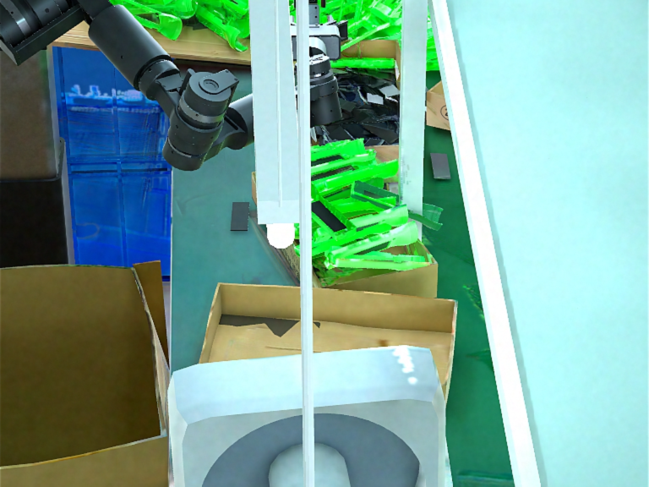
the point at 371,412 distance to camera: 2.96 meters.
depth to the green housing located at 215,22: 4.52 meters.
camera range to the point at 288,346: 3.68 meters.
far object the point at 220,191 vs the point at 202,378: The point at 220,191.
more distant: the point at 130,210 or the point at 206,372: The point at 130,210.
true distance the point at 220,191 to the green housing located at 215,22: 0.53 meters.
